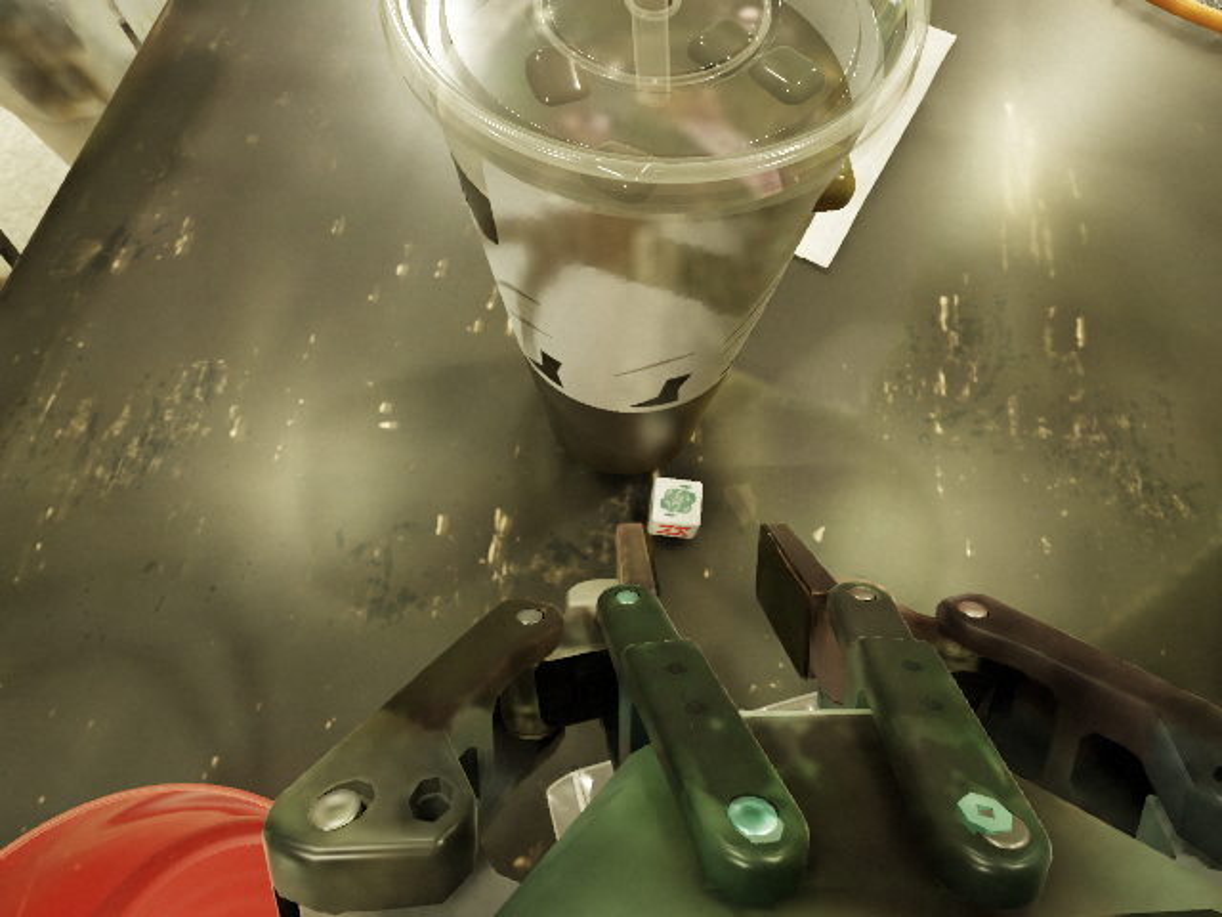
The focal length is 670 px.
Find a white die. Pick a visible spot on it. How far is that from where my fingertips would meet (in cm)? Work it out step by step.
Where the fingertips would meet: pixel (701, 557), depth ~ 17.4 cm
White die: pixel (667, 505), depth ~ 22.2 cm
Forward = object depth - fingertip depth = 22.2 - 17.4 = 4.8 cm
Right of the fingertips ~ -0.5 cm
Down from the fingertips ~ -1.0 cm
Distance = sqrt(forward**2 + right**2 + down**2) = sqrt(4.8**2 + (-0.5)**2 + (-1.0)**2) = 4.9 cm
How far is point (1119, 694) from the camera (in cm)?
10.0
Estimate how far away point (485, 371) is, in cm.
25.9
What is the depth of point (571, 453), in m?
0.241
